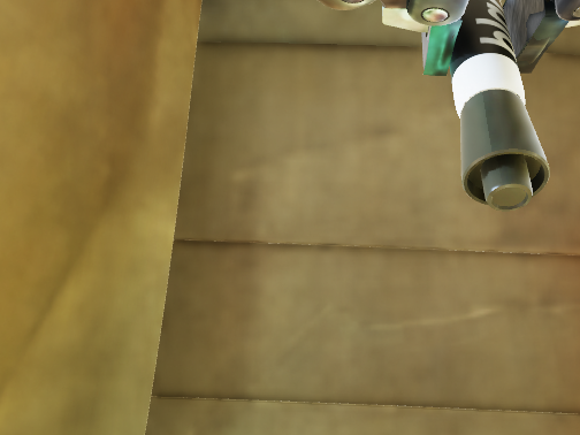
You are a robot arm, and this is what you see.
[request] The surface at column 47, row 62 is how far from the camera? Give it in m.
[reply] 0.245
[request] From this vantage point, how far off is the surface at column 285, row 320? Give it in m.
[reply] 0.384
[request] Work out whether the surface at column 143, row 361 or the surface at column 334, row 105 is the more distant one.
[reply] surface at column 334, row 105
[request] Of the surface at column 509, row 314 and the surface at column 166, row 162, is the latter farther from the camera?
[reply] no
[request] Is the surface at column 276, row 62 at less than 0.21 m from the camera?
[reply] no
[request] Estimate the true distance between the surface at column 334, row 105 and the surface at column 166, row 162. Give it in m.
[reply] 0.162
